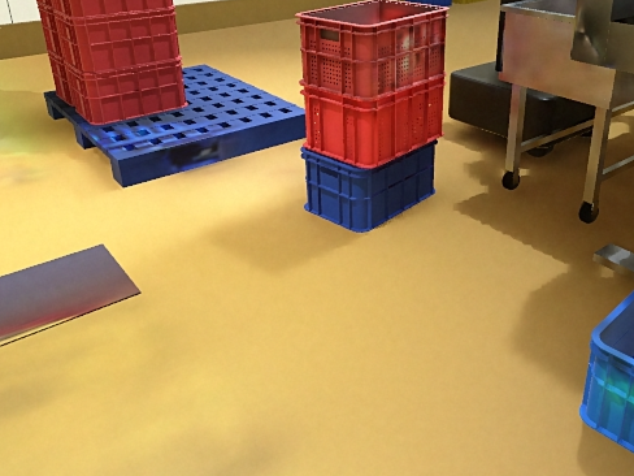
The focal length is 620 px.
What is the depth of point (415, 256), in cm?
211.4
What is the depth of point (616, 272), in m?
2.02
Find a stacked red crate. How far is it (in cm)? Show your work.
Location: (402, 117)
Opposite edges: (305, 128), (442, 118)
Apparent size = √((442 − 305)² + (128 − 118)²) = 137 px
Actual size ≈ 54.6 cm
Depth = focal length × actual size / apparent size = 620 × 54.6 / 137 = 247.1 cm
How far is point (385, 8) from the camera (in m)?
2.46
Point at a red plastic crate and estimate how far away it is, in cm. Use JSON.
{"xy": [367, 56], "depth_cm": 203.0}
